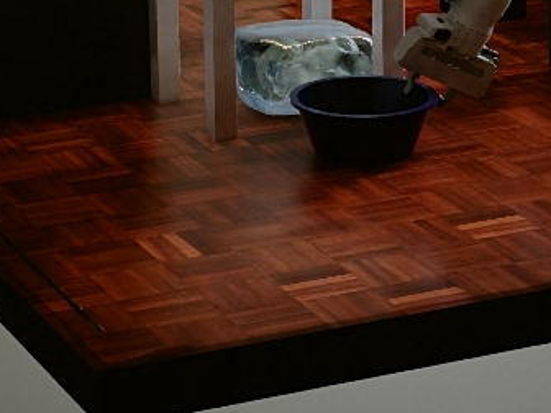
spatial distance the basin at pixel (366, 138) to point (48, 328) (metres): 0.85
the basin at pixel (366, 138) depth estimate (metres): 4.47
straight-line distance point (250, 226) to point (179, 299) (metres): 0.35
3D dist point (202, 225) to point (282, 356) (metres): 0.51
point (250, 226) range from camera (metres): 4.22
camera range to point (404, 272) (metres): 4.00
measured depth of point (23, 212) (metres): 4.31
